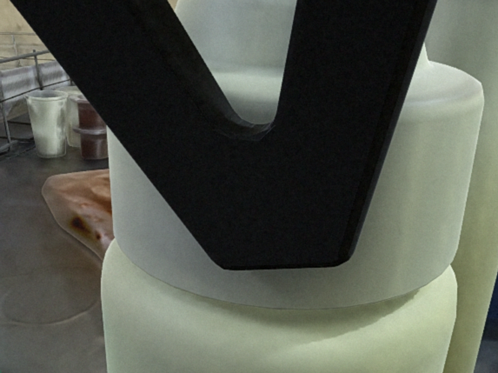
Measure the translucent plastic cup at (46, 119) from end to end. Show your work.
True span ≈ 7.4 cm
Endpoints: (46, 90), (46, 157)
Apparent span = 157 − 90 = 67 px
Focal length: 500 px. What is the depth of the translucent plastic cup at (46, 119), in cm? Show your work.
Depth = focal length × true span / apparent span = 500 × 7.4 / 67 = 55.2 cm
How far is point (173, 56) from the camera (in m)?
0.042
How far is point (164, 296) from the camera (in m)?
0.065
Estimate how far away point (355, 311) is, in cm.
6.3
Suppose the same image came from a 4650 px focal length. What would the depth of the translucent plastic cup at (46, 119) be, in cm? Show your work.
Depth = focal length × true span / apparent span = 4650 × 7.4 / 67 = 513.6 cm
